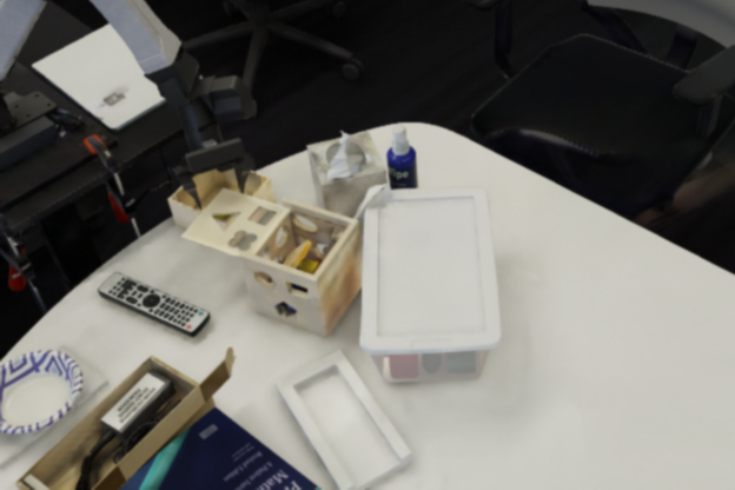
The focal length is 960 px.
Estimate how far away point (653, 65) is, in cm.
227.0
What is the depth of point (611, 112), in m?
2.146
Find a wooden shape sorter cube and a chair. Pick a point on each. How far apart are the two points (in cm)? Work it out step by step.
Wooden shape sorter cube: at (318, 308), depth ≈ 148.8 cm
Chair: at (259, 7), depth ≈ 320.9 cm
Difference in the image plane ≈ 98.0 cm
Depth difference = 320.9 − 148.8 = 172.1 cm
Total distance = √(difference in the image plane² + depth difference²) = √(98.0² + 172.1²) = 198.0 cm
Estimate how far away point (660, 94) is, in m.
2.185
